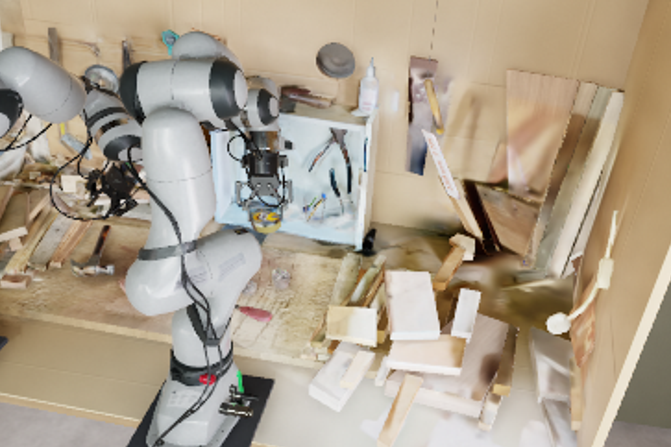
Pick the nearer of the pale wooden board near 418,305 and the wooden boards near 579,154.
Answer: The pale wooden board.
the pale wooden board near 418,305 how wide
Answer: 0.12 metres.
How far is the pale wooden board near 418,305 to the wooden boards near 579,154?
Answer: 0.67 metres.
